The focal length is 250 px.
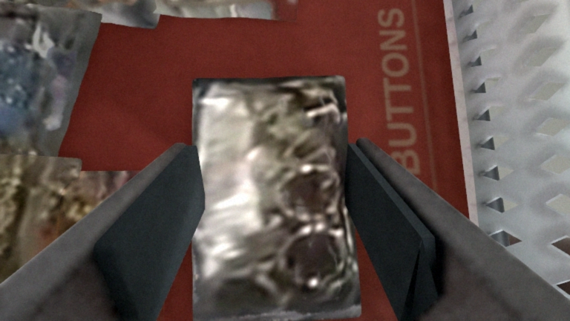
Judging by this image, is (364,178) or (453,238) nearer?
(453,238)

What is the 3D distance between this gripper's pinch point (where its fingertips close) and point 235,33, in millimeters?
77

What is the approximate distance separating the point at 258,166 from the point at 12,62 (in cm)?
12.6

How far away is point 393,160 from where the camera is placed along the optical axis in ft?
0.197

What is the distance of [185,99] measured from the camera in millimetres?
113

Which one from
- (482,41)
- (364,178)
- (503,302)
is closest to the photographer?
(503,302)

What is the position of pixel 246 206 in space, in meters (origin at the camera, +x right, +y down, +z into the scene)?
(-0.012, 0.014, 0.077)

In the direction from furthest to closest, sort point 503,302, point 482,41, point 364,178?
point 482,41 → point 364,178 → point 503,302

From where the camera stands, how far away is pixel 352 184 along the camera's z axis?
2.85 inches

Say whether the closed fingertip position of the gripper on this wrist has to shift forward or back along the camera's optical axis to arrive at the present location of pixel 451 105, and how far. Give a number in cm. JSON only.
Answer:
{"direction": "forward", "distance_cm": 3.0}

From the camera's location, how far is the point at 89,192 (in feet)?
0.335

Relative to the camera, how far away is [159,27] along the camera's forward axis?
120 mm

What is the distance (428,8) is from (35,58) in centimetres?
18.2

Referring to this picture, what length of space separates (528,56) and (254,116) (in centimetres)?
9.6

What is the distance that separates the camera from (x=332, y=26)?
11.9 centimetres

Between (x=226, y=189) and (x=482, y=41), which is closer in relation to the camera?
(x=226, y=189)

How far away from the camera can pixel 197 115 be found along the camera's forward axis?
0.278 feet

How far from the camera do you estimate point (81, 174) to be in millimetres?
105

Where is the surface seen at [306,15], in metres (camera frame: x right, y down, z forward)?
(0.010, -0.069, 0.120)

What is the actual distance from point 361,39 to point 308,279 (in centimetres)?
10.5

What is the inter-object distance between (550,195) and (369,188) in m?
0.064

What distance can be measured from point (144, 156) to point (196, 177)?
0.049 meters

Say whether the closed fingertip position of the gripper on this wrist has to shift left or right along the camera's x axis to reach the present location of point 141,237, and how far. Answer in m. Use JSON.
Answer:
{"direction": "left", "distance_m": 0.021}

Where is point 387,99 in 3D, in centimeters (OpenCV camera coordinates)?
(4.6, -2.7, 11.1)

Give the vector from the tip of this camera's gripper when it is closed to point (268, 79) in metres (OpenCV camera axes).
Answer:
(-0.002, -0.033, 0.007)

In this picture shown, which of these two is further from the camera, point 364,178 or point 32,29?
point 32,29

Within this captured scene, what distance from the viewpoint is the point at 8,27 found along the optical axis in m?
0.116
